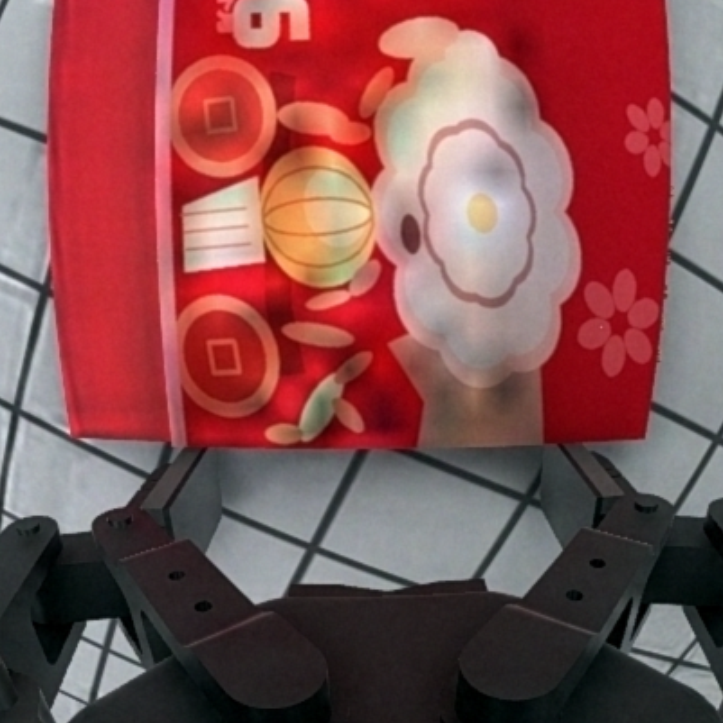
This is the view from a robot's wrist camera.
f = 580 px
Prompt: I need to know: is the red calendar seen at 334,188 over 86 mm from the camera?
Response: Yes.

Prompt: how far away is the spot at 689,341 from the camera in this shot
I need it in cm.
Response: Approximately 13.7 cm.

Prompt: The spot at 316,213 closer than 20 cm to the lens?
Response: Yes.

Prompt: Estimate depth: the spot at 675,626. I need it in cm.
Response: Approximately 16.3 cm.

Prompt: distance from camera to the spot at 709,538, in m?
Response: Approximately 0.093 m.

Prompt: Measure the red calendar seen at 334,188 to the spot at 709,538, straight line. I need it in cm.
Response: Approximately 10.4 cm.

